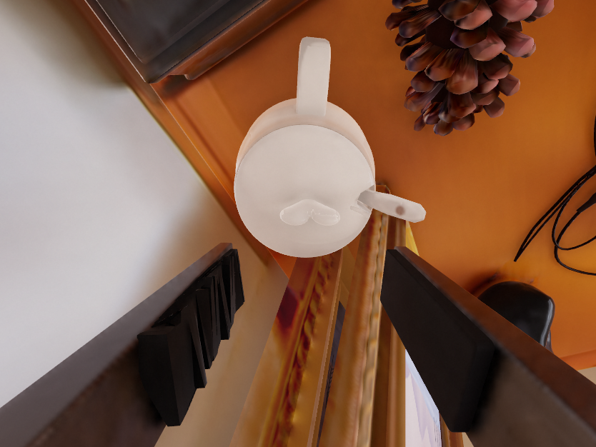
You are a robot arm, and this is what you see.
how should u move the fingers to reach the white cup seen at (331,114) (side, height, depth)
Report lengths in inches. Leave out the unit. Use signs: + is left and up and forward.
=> 0, 2, 3
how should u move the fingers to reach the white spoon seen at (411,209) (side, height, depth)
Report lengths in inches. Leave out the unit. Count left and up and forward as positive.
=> -2, 1, 2
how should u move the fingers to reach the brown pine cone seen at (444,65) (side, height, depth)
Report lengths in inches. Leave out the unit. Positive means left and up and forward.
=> -2, 3, 3
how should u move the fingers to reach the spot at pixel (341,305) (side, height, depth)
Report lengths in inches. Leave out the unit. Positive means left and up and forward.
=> -1, -3, 5
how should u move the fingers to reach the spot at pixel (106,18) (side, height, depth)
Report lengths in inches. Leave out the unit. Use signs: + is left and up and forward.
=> 3, 4, 2
